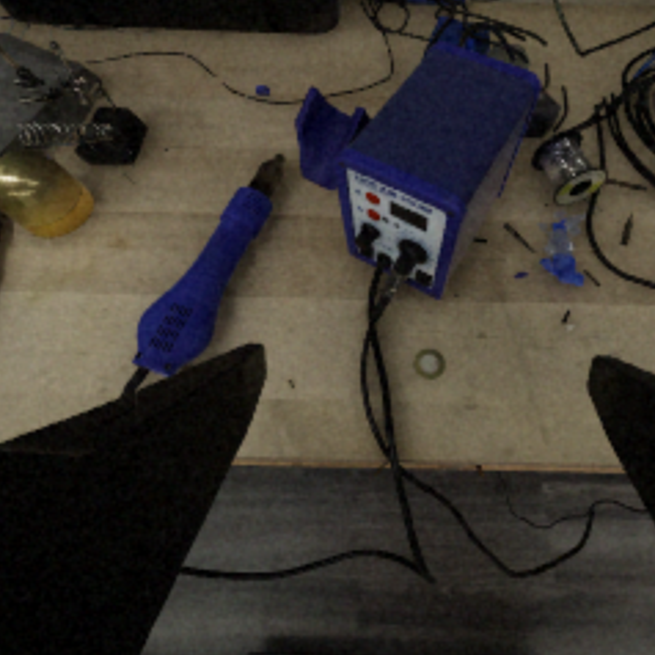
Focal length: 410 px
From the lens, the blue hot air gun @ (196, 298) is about 359 millimeters away.
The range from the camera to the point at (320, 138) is 330 millimeters.
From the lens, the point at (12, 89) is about 481 millimeters away.
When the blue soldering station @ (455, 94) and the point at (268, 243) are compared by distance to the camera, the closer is the blue soldering station @ (455, 94).
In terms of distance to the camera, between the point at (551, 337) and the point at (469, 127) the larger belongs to the point at (551, 337).
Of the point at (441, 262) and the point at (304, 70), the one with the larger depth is the point at (304, 70).
